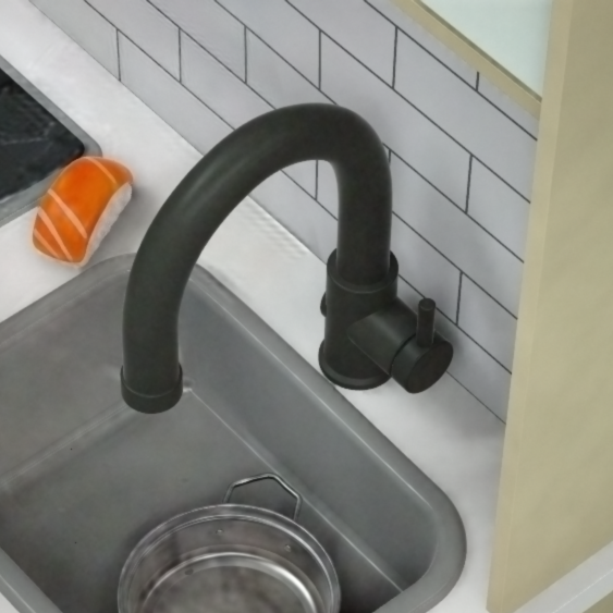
The estimated depth of the silver metal pot from the camera is 1.35 meters.
To fit around the orange salmon sushi toy, the fingers should spread 0.03 meters.
Looking through the camera, the orange salmon sushi toy is about 1.38 meters away.
